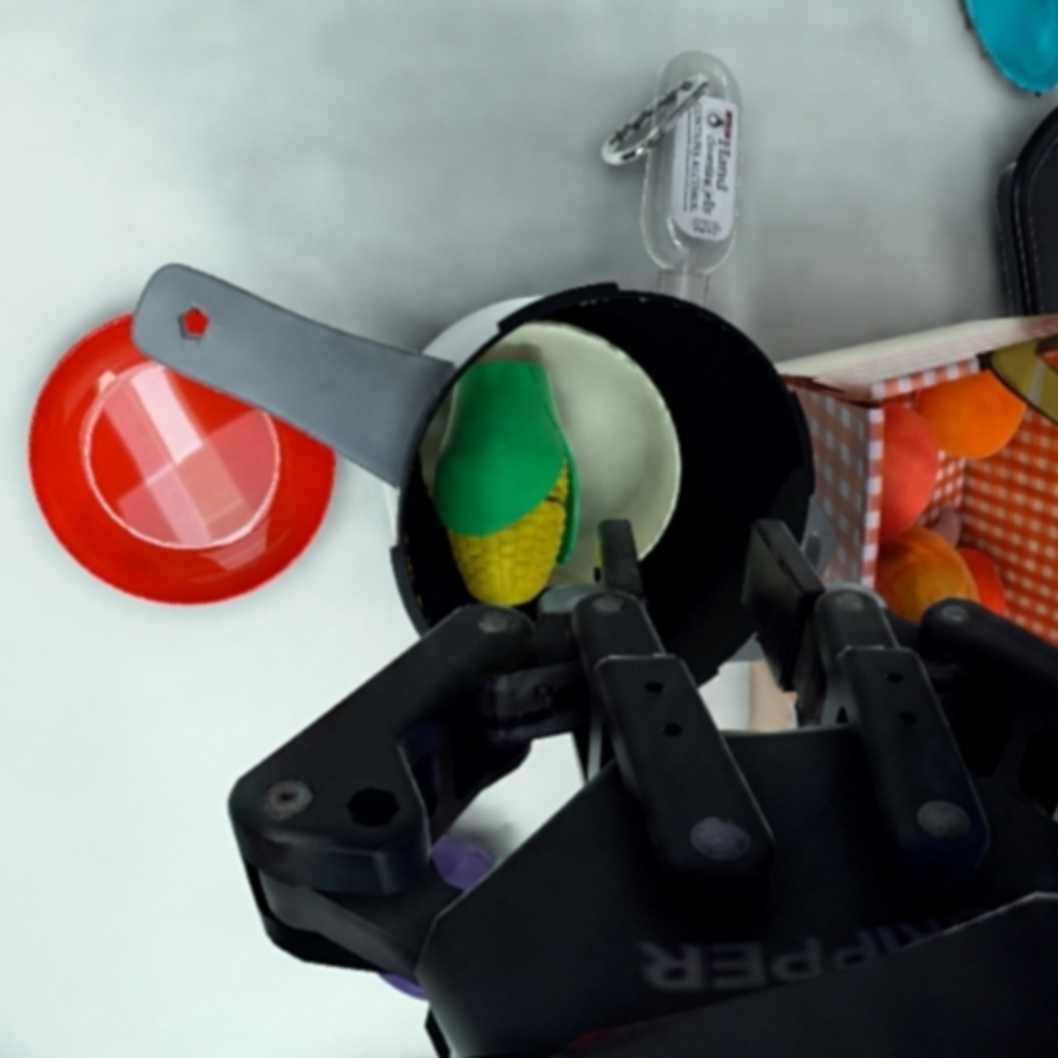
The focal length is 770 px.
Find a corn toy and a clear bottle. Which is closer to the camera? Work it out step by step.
Corn toy: at (520, 501), depth: about 21.0 cm
Clear bottle: at (679, 198), depth: about 23.9 cm
Compare the depths: 21.0 < 23.9
Closer: corn toy
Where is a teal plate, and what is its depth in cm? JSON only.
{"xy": [1026, 29], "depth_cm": 27.8}
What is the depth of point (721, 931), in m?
0.06
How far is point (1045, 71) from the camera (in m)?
0.29
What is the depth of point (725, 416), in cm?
23.5
